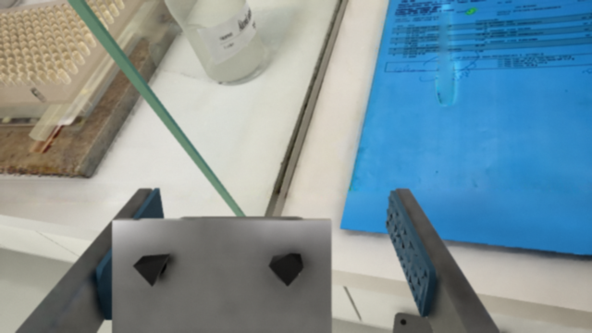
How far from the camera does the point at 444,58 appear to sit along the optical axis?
37.2cm

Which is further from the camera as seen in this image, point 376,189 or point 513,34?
point 513,34

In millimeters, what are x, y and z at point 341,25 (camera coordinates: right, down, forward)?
(54, -167, 467)

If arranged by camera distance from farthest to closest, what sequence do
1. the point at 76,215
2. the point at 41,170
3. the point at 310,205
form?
the point at 41,170 → the point at 76,215 → the point at 310,205

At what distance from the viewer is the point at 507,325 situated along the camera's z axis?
2.480ft

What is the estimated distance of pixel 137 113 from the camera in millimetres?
473

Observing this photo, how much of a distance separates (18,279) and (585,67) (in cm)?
189.5

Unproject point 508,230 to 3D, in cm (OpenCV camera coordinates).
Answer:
(14.2, 4.3, 26.5)

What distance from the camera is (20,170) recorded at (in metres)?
0.451

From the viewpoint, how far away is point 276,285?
0.049 metres

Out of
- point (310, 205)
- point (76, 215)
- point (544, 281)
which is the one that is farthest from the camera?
point (76, 215)

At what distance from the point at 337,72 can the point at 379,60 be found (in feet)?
0.157

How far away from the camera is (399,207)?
5.89 inches

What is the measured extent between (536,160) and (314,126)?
187mm

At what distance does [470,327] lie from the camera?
0.311ft

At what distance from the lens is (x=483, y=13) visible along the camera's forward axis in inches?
15.53

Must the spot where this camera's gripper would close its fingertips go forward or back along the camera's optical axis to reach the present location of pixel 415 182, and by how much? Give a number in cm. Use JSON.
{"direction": "forward", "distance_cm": 13.7}

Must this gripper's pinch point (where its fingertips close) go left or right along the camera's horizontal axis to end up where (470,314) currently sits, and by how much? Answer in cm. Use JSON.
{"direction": "right", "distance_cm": 5.3}

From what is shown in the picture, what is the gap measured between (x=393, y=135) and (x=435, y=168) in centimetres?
4.8

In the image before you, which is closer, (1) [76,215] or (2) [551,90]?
(2) [551,90]

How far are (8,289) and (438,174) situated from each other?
1815 millimetres

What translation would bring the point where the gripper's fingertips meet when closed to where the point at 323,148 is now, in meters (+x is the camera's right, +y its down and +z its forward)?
(0.034, -0.035, 0.197)

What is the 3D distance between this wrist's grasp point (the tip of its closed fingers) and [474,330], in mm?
92

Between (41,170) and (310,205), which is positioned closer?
(310,205)

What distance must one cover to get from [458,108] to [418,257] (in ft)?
0.802

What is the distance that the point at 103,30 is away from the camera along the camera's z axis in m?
0.159

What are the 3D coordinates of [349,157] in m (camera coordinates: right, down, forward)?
(0.047, -0.008, 0.350)
